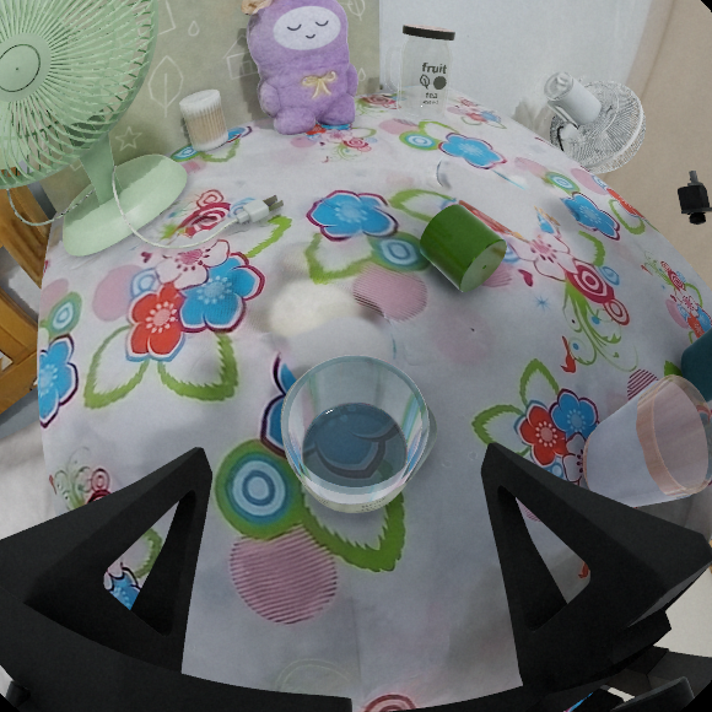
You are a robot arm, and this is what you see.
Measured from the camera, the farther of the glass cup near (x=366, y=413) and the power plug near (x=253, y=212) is the power plug.
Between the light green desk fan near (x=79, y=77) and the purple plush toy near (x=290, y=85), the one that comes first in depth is the light green desk fan.
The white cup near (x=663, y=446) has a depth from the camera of 6.3 in.
